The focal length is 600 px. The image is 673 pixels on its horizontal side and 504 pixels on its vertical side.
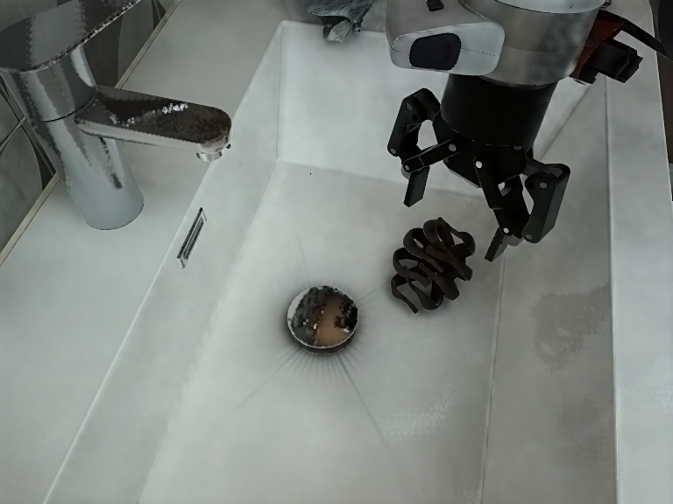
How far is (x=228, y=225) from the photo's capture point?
0.57 metres

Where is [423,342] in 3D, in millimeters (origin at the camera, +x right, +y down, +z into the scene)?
(80, 84, 556)

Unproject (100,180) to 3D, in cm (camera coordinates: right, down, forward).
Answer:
(-17.0, -5.1, 43.3)

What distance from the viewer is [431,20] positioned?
0.37 meters

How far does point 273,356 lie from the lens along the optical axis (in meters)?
0.55

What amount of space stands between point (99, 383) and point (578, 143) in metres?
0.46

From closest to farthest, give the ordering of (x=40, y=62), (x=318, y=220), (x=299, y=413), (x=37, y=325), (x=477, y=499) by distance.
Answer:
(x=40, y=62)
(x=37, y=325)
(x=477, y=499)
(x=299, y=413)
(x=318, y=220)

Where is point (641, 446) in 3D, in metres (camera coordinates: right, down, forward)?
(0.188, 0.120, 0.371)

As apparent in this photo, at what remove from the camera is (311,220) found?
637 mm

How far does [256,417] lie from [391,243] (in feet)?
0.73

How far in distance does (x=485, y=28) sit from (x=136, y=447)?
1.257 ft

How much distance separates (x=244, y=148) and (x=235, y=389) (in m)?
0.23

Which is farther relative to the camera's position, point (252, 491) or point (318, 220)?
point (318, 220)

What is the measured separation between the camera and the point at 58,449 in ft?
1.23

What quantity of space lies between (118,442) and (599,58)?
437 millimetres

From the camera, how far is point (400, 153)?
0.52 m

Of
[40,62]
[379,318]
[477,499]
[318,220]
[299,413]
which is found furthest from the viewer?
[318,220]

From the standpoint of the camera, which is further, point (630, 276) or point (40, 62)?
point (630, 276)

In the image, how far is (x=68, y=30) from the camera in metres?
0.37

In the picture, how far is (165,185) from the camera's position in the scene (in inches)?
19.75

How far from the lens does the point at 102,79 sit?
1.796 feet

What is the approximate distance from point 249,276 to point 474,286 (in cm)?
22.2
